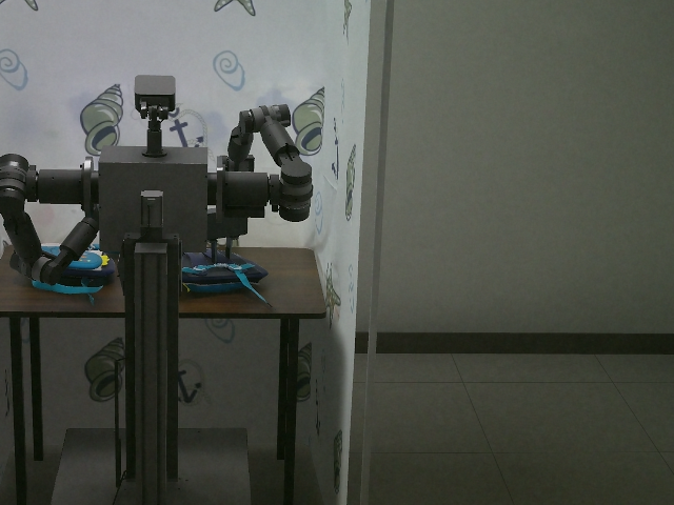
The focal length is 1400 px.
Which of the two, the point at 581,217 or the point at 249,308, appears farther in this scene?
the point at 581,217

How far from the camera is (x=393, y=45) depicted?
17.419 feet

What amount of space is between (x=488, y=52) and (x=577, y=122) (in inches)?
18.22

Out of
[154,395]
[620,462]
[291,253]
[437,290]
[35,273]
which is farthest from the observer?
[437,290]

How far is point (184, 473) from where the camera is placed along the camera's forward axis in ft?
13.028

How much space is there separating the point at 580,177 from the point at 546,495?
1465mm

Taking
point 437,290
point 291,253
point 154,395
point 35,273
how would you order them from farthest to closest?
point 437,290
point 291,253
point 35,273
point 154,395

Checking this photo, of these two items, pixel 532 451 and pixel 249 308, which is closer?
pixel 249 308

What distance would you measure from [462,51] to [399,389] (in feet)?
4.336

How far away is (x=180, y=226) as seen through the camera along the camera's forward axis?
12.214 ft

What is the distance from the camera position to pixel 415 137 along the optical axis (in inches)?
213.92

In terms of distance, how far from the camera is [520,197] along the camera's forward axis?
218.54 inches

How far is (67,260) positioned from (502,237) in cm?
218.4

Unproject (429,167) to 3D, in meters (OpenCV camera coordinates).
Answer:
(0.361, -0.332, 5.478)

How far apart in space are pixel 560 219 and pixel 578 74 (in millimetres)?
590

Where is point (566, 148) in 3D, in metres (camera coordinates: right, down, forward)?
(0.902, -0.409, 5.502)

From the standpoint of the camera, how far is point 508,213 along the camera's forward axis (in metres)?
5.568

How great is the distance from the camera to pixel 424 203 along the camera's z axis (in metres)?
5.525

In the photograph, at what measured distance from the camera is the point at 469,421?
5131mm

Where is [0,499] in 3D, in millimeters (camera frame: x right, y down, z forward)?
(-1072, 787, 4449)

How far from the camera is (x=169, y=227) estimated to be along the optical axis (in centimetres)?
372.1

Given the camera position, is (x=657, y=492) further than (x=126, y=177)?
Yes

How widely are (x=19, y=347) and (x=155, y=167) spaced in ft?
2.670
